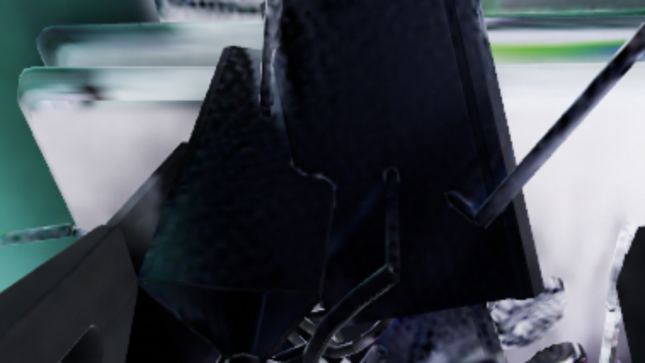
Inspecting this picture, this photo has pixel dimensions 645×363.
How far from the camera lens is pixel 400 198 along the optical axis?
0.090 m

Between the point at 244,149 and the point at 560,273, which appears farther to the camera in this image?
the point at 560,273

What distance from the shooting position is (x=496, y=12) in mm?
129

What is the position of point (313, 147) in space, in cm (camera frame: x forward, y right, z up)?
(9.4, -0.1, 0.5)

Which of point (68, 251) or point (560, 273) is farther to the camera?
point (560, 273)

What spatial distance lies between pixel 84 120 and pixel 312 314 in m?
0.060

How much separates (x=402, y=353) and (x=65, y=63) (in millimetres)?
94

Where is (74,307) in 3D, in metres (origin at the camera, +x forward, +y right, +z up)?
(0.080, -0.031, -0.016)

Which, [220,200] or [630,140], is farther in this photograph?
[630,140]

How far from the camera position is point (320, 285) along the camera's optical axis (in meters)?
0.082

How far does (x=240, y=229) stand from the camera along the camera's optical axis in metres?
0.089

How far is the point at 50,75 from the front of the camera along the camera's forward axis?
0.125 m

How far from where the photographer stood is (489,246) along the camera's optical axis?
8.7 centimetres

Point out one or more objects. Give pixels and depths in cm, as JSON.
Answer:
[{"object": "clip", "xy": [325, 167], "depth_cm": 9.3}]

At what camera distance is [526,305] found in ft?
0.433

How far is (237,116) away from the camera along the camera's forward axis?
10.4 cm

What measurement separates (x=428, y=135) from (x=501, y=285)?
2.4cm

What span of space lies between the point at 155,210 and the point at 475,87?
0.067m
